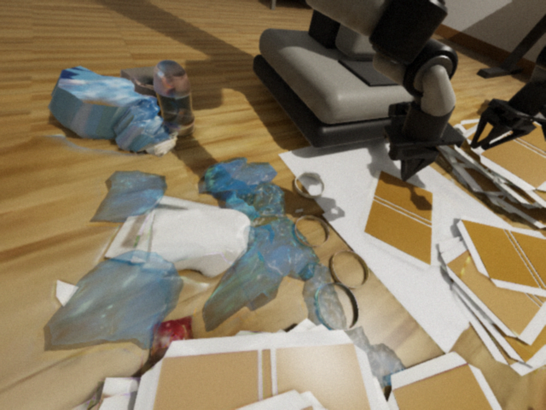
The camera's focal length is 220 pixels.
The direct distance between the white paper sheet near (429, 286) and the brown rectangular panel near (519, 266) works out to 10 inches.
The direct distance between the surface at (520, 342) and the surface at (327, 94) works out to 25 inches.
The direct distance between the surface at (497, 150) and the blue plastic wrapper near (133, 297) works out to 39 inches.
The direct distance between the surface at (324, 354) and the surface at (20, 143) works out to 30 inches.
